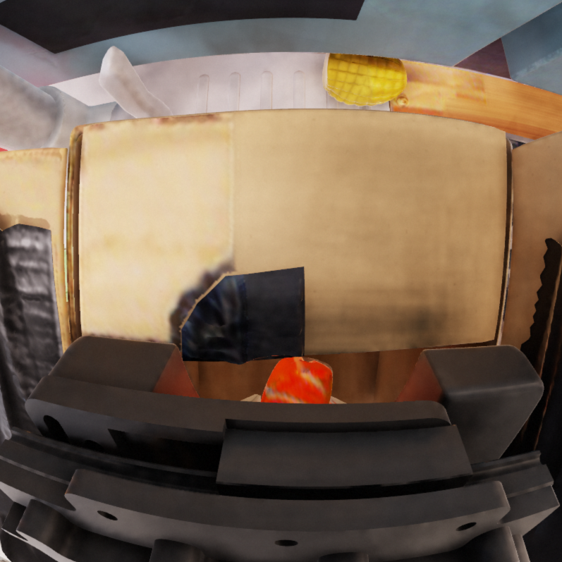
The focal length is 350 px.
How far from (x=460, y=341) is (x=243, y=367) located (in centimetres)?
13.5

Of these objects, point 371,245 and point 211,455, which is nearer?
point 211,455

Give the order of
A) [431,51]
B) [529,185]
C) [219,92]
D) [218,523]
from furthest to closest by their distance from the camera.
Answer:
[219,92] > [431,51] > [529,185] > [218,523]

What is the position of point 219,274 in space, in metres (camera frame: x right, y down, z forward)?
(-0.013, -0.001, 0.074)

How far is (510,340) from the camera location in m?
0.07

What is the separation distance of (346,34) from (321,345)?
0.376 feet

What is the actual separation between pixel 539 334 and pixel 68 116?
0.17 m

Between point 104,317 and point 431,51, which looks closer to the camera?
point 104,317

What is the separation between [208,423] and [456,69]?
0.23 metres

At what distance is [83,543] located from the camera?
34 millimetres

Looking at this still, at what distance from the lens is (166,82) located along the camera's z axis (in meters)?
0.18

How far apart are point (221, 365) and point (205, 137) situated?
0.478 ft

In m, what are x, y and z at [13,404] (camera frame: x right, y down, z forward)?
(-0.073, 0.035, 0.072)

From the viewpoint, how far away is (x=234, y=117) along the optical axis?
2.67 inches

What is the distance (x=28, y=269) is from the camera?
0.07 metres

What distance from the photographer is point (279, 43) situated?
0.12 m

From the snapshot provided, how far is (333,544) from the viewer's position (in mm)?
29

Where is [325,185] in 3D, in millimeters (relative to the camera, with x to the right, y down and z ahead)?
(9, -20, 70)

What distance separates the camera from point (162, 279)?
0.07 metres

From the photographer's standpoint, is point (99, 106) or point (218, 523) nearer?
point (218, 523)

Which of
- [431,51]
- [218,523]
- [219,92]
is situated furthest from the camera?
[219,92]

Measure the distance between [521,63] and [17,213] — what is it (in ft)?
0.66

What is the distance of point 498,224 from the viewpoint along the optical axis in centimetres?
7.1
